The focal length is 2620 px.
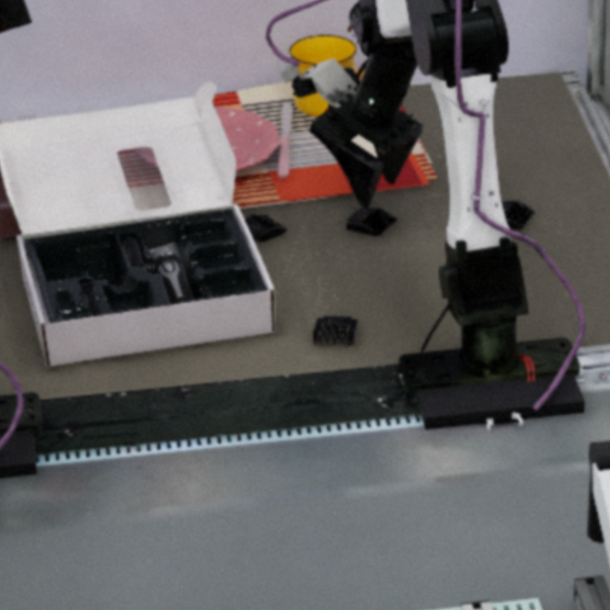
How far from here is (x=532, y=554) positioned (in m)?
2.688

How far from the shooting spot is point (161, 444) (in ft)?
9.477

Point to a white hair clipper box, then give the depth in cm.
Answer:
(146, 173), 329.2 cm

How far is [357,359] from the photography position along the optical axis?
9.924ft

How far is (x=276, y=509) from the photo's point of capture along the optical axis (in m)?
2.775

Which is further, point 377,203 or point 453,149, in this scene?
point 377,203

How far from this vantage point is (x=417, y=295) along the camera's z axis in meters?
3.141

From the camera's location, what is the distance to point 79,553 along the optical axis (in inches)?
107.16

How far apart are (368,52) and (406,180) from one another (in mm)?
309

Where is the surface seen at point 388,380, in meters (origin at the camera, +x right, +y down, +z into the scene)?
(0.095, 0.086, 2.979)

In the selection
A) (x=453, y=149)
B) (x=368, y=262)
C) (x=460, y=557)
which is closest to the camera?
(x=460, y=557)

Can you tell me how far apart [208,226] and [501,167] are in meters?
0.434

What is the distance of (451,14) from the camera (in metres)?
2.859

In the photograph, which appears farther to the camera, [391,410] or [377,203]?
[377,203]

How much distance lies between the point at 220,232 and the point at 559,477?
61.8cm

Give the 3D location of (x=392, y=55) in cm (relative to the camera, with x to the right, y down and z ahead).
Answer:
(10.5, -29.8, 312.6)

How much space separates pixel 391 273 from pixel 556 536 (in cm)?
57.4

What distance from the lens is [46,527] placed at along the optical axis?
2.763 metres
